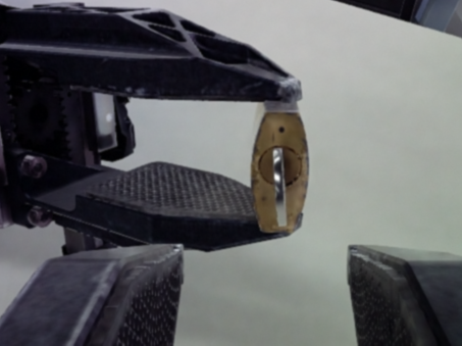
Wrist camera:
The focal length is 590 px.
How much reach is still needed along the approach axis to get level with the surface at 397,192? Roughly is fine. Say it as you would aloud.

Eleven inches

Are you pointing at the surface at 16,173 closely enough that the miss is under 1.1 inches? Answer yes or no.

No

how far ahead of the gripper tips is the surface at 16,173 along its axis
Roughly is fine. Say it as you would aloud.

Three inches

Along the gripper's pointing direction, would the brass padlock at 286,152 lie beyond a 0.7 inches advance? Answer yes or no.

Yes

